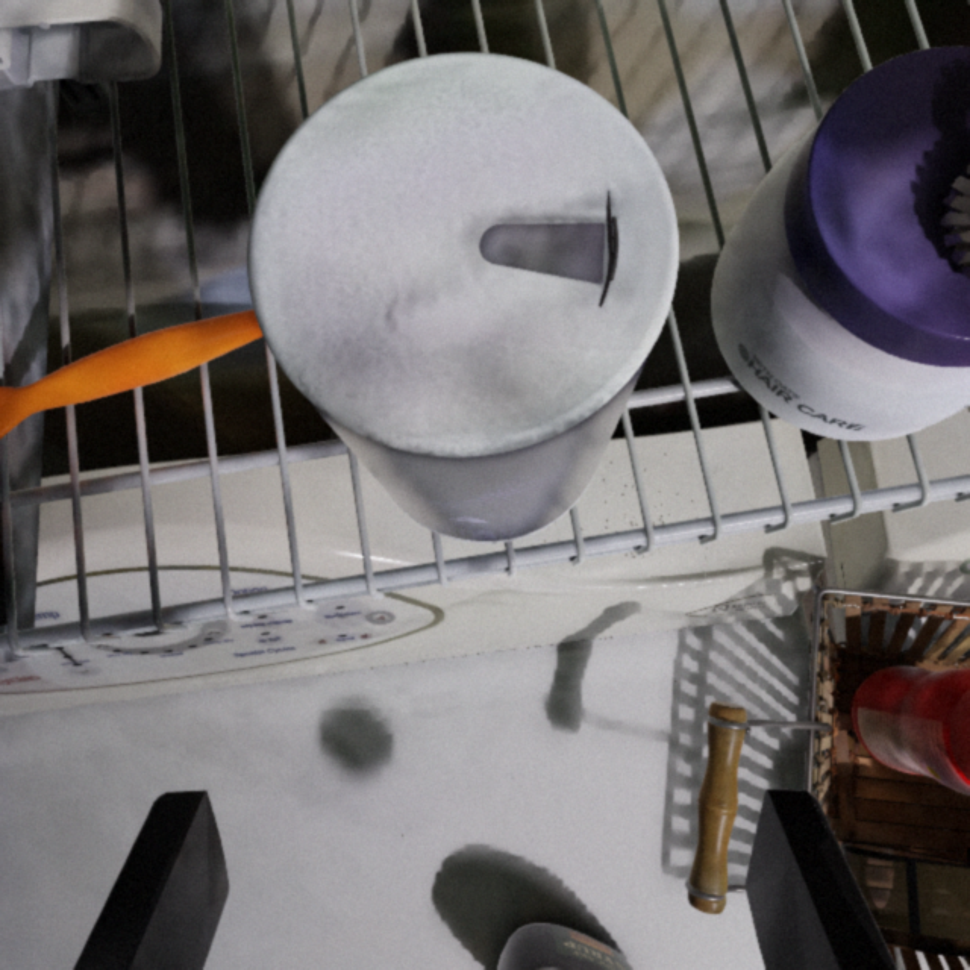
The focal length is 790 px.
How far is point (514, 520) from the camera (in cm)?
23.5
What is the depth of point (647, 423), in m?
1.442
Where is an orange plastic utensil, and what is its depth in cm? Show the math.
Pixel: (99, 379)
Opposite edges: (116, 344), (132, 389)
Size in the image = sqrt((132 - 116)^2 + (389 - 344)^2) = 48 px
Actual size ≈ 1.7 cm
Depth = focal length * actual size / size in the image = 790 * 1.7 / 48 = 28.0 cm
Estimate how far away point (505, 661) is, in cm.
57.4
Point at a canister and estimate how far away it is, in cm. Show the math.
Pixel: (496, 252)
Opposite edges: (365, 465), (549, 66)
Size in the image = sqrt((549 - 365)^2 + (465 - 66)^2) = 439 px
Actual size ≈ 8.9 cm
Depth = focal length * actual size / size in the image = 790 * 8.9 / 439 = 16.0 cm
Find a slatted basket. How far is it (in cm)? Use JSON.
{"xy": [863, 808], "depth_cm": 53.7}
